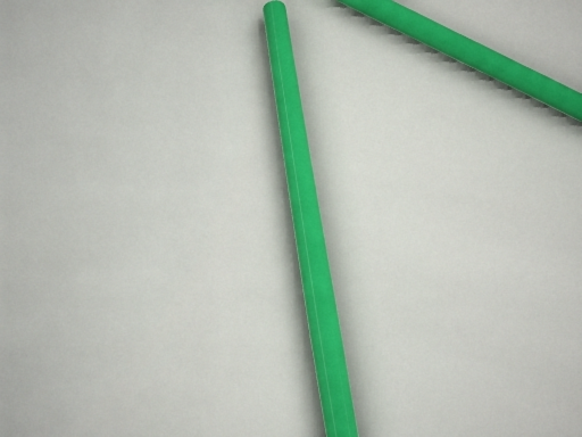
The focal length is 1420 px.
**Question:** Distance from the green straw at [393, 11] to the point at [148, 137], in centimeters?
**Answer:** 8.9

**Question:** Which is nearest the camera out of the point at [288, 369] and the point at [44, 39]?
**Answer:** point at [288, 369]

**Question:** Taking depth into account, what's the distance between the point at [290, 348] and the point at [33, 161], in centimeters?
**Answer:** 10.2

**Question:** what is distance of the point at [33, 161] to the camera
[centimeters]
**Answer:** 43.3

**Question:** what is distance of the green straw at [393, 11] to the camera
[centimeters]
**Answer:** 45.4

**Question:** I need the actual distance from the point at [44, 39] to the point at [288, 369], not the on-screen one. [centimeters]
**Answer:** 14.5

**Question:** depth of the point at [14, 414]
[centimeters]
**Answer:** 38.5

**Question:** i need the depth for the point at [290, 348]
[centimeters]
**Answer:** 39.4

